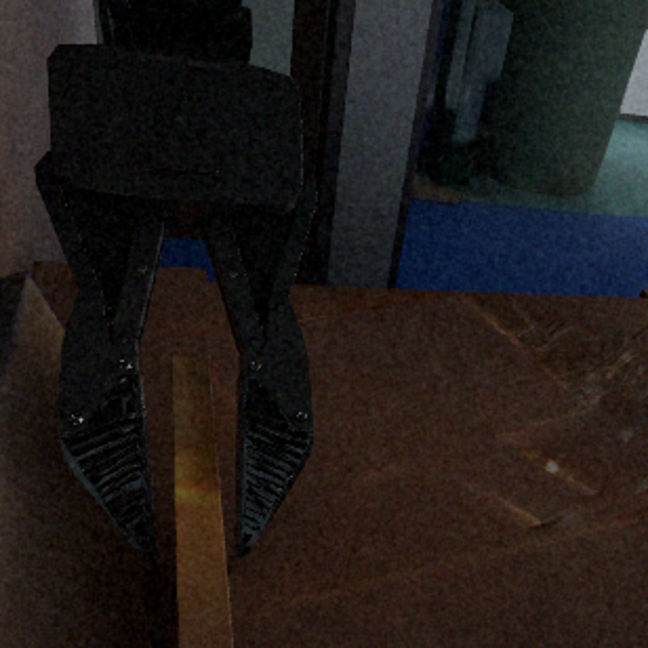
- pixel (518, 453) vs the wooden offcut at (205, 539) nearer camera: the wooden offcut at (205, 539)
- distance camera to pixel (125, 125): 28.0cm
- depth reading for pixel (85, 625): 28.6cm
